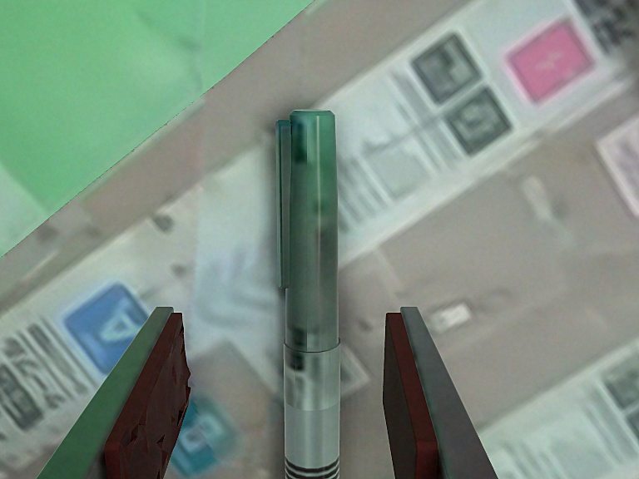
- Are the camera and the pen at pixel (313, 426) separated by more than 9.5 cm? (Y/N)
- Y
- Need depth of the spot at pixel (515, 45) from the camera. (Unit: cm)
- Maybe 15.0 cm.
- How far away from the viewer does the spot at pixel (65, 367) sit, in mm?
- It's 168 mm away.
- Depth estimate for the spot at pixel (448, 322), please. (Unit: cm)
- 16.5 cm from the camera.
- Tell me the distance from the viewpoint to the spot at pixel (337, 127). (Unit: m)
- The depth is 0.154 m.
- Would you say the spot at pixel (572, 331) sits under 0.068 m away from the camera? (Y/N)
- N
